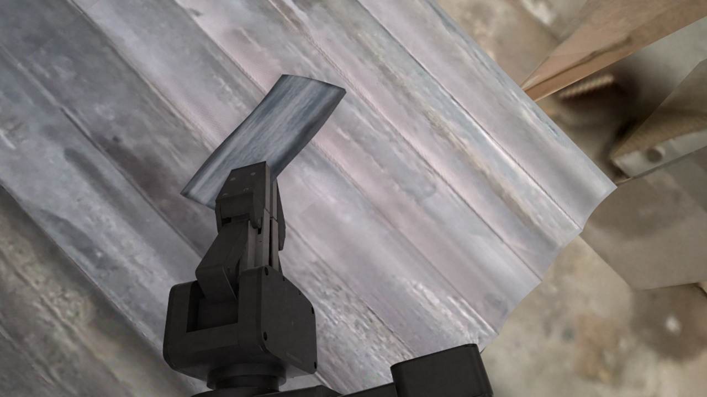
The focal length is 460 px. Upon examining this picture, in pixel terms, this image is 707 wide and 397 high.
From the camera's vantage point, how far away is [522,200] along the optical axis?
1.329 ft

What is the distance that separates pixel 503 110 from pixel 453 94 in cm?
5.2

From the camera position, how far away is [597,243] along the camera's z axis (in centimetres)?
121.2

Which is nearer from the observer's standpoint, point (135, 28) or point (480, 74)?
point (135, 28)

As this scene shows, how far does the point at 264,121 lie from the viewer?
34.4 cm

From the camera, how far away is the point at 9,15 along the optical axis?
1.148 ft

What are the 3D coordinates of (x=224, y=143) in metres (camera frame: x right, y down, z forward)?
(-0.097, -0.041, 0.348)

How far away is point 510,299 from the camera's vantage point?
0.384 m

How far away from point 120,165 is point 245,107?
10.3 centimetres

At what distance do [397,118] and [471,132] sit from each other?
6.8 cm

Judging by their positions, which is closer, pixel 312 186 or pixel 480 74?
pixel 312 186

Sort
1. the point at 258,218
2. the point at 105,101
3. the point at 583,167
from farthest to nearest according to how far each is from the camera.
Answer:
the point at 583,167 > the point at 105,101 > the point at 258,218

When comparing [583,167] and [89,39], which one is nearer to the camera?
[89,39]

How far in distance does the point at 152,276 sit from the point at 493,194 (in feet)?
0.926

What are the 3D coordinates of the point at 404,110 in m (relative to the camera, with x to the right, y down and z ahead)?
(0.044, -0.077, 0.402)

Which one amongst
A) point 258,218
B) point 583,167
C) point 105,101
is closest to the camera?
point 258,218

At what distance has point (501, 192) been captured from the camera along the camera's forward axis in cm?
40.4

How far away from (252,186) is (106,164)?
0.126 meters

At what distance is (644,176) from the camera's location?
3.209 ft

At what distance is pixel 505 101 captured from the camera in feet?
1.390

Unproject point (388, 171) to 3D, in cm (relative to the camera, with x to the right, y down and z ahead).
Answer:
(2.9, -2.2, 38.7)

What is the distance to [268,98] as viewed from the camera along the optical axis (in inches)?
14.13

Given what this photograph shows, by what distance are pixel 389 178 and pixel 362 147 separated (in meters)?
0.034
